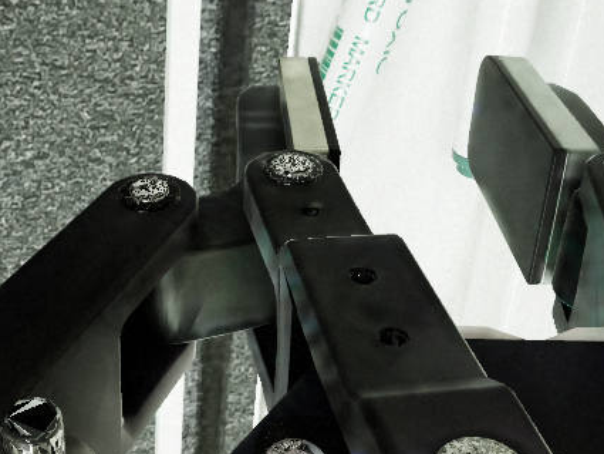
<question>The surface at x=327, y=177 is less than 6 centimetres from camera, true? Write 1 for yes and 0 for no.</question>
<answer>0</answer>
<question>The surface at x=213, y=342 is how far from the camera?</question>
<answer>118.6 centimetres</answer>
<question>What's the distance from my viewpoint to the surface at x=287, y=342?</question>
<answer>9.9 centimetres</answer>
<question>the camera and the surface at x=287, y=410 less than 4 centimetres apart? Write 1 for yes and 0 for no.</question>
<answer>0</answer>
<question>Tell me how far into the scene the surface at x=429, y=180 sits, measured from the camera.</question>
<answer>30.5 centimetres</answer>
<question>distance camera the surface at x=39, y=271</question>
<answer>9.8 centimetres</answer>
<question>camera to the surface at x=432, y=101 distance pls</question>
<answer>28.9 centimetres</answer>
